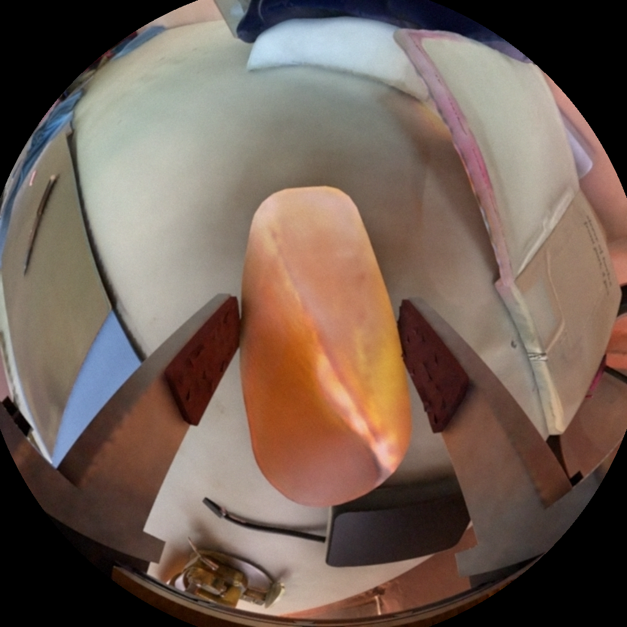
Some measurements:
Does the orange rounded slab at (316,424) lie beyond 43 mm of the camera? Answer yes or no.
Answer:
yes
Does the black rectangular block at (408,512) appear closer to the camera than the white cloth at (396,72) in this picture? Answer yes or no.
Answer:
yes
So how far away from us is the spot at pixel (250,412) in this picture? (in millimetres) Answer in a sentence.
Answer:
Looking through the camera, the spot at pixel (250,412) is about 69 mm away.
Tell me the distance from the viewpoint to the spot at pixel (365,275). (in millimetres) Answer in a sentence.
Answer:
In this image, the depth of the spot at pixel (365,275) is roughly 72 mm.
How far away does the spot at pixel (59,342) sit from the point where this was shot? (in millimetres) Answer in a sentence.
Answer:
The spot at pixel (59,342) sits 119 mm from the camera.
Tell which is farther away: the spot at pixel (291,202) or the spot at pixel (110,351). Answer in a sentence.
Answer:
For the spot at pixel (291,202) versus the spot at pixel (110,351), the deeper object is the spot at pixel (110,351).
How far is the orange rounded slab at (316,424) located from the white cloth at (396,72)? (in millimetres) Answer in a sentence.
Answer:
The real-world distance between the orange rounded slab at (316,424) and the white cloth at (396,72) is approximately 254 mm.
